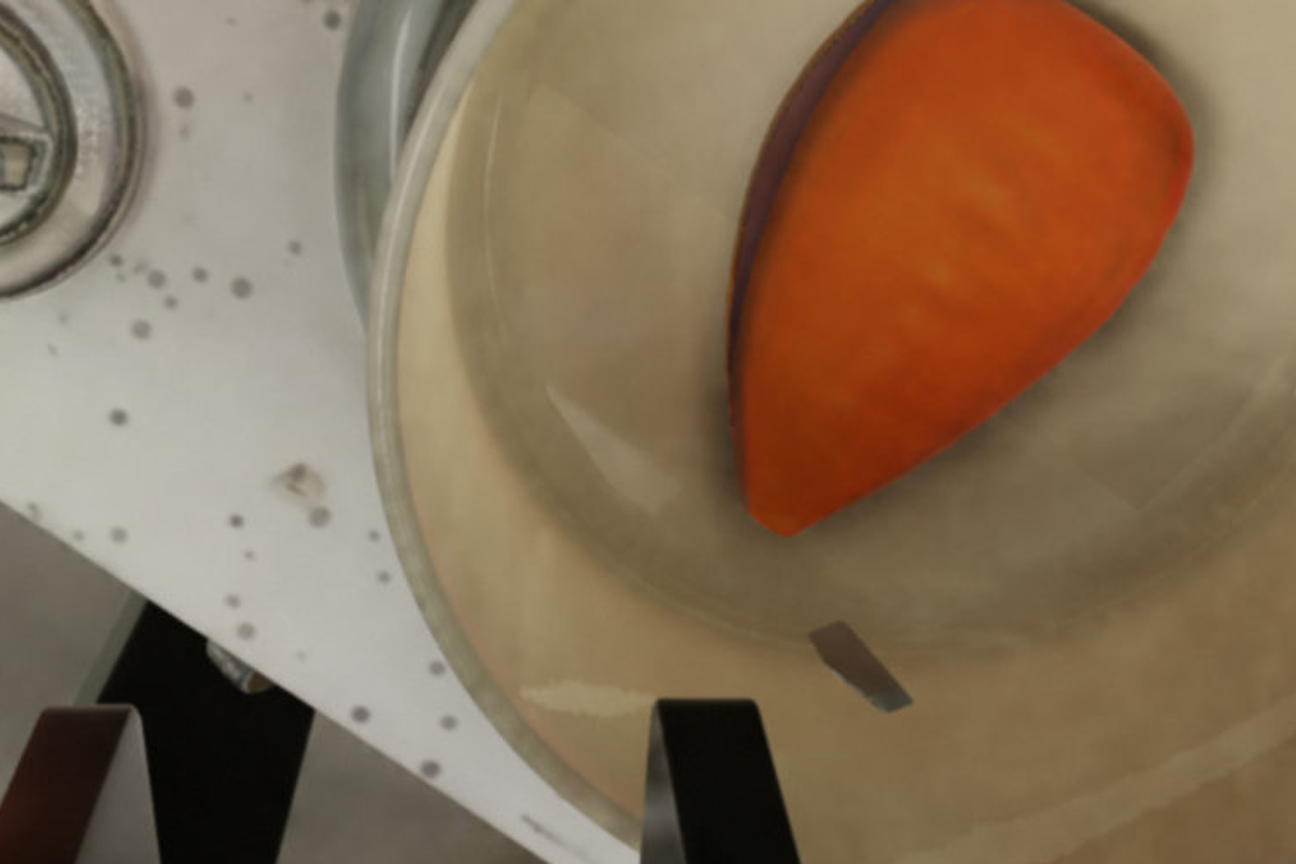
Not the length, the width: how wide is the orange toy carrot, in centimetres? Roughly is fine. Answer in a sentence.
In reality, the orange toy carrot is 4 cm wide.
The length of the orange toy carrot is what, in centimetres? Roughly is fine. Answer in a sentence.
The estimate for the length of the orange toy carrot is 6 cm.
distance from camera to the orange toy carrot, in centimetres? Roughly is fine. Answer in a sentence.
The orange toy carrot appears at a camera distance of 17 cm.
